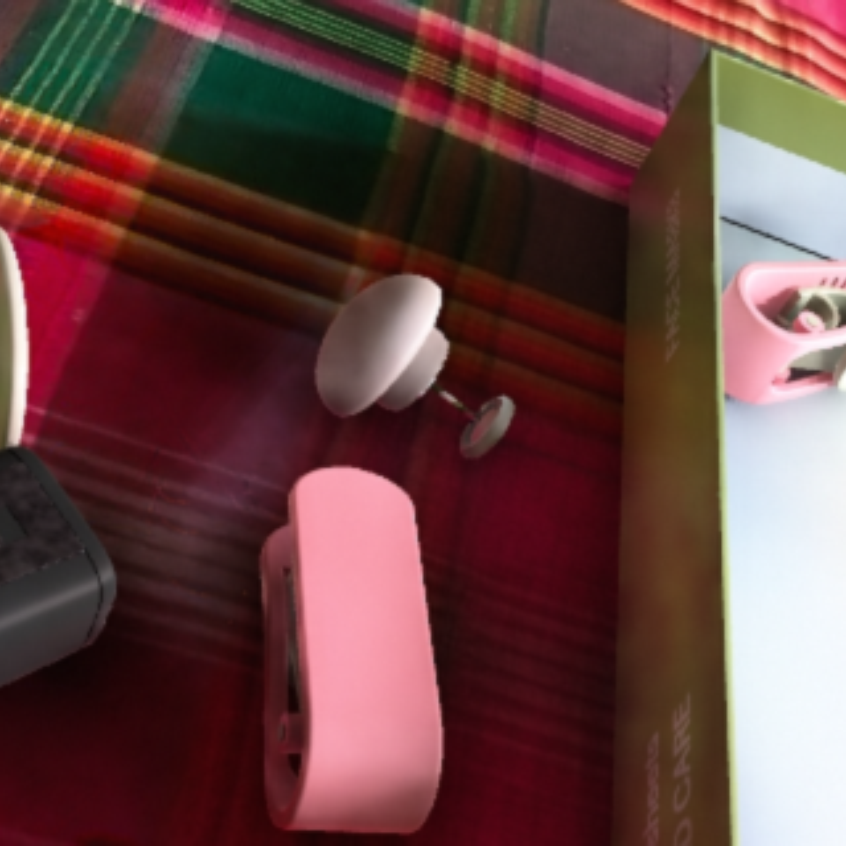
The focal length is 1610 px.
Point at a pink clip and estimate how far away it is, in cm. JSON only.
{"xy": [352, 538], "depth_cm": 22.3}
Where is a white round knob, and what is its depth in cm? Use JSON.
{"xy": [379, 355], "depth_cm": 24.8}
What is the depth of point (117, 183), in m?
0.278
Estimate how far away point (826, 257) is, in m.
0.351
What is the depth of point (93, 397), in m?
0.246
